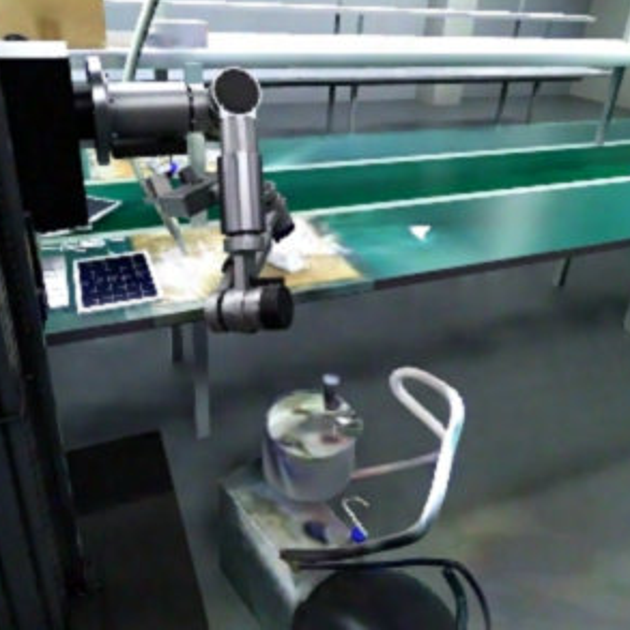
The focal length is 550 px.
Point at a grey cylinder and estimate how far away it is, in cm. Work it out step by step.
Position in the image: (306, 463)
Opposite edges: (309, 389), (309, 500)
Size in pixels = 500 − 389 = 111 px
True size ≈ 23.2 cm
Distance from the camera = focal length × true size ÷ size in pixels = 550 × 23.2 ÷ 111 = 115.0 cm
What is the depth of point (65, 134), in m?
0.721
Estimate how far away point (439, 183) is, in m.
1.858
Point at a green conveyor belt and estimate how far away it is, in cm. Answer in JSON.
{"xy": [383, 179], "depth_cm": 187.2}
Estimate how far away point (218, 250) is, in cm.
131.7
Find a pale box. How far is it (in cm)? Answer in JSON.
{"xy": [175, 33], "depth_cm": 130.6}
